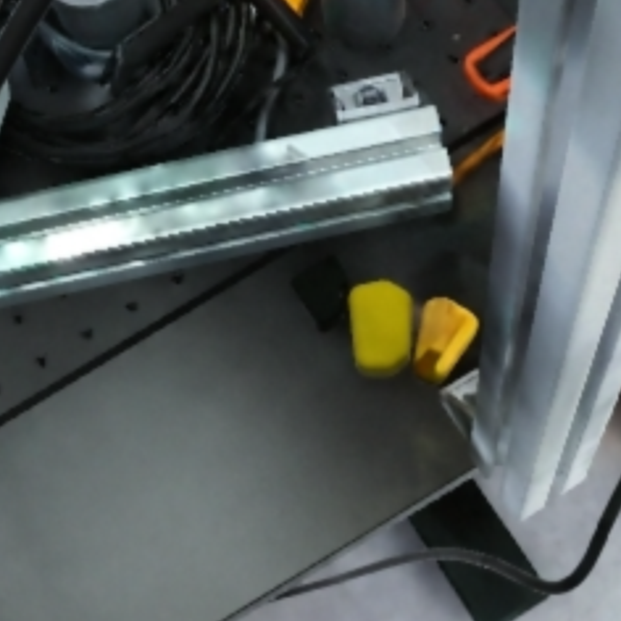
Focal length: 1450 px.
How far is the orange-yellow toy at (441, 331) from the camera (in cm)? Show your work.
Real span ≈ 4.0 cm
Edges: (413, 375), (459, 305)
Span in the image = √((459 − 413)² + (375 − 305)²) = 84 px
Depth = focal length × real span / span in the image = 1450 × 4.0 / 84 = 69.0 cm
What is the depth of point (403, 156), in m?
0.680
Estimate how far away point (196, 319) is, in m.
0.702
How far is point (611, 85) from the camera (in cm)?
29.5
